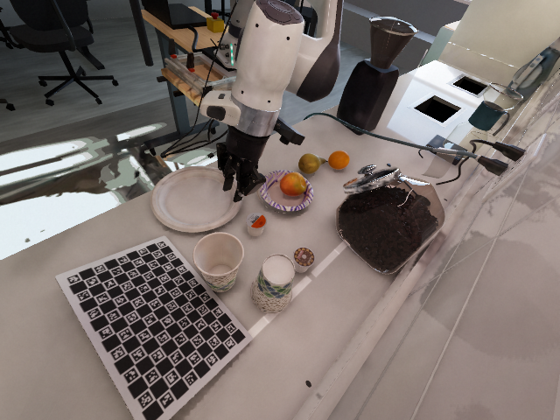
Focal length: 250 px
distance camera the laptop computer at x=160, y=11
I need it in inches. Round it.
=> 52 inches
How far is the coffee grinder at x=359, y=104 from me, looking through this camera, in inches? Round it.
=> 35 inches
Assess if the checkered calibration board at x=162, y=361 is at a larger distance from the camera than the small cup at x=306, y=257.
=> No
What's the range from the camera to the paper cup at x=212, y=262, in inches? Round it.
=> 21 inches
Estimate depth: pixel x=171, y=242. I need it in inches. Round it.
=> 22 inches
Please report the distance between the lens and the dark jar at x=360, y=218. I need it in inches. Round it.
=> 22 inches
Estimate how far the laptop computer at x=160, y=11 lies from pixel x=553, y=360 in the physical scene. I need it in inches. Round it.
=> 72 inches
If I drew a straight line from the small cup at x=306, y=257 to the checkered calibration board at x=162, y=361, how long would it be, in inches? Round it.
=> 12 inches
